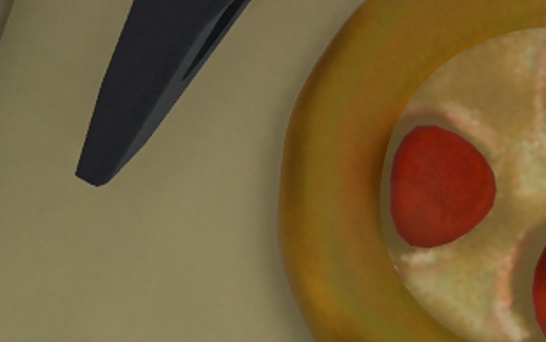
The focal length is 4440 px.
[request] camera to point 250,142 distance pls
(Unit: inches) Answer in a sentence.
[reply] Along the camera's viewing axis, point 250,142 is 24.5 in out.
[request] Can you tell how far point 4,147 is from the camera in inches? Answer in a sentence.
[reply] By my estimate, point 4,147 is 24.6 in from the camera.
[request] Where along the depth axis is point 454,129, counting from the camera in inches? Answer in a sentence.
[reply] Point 454,129 is at a depth of 23.5 in.
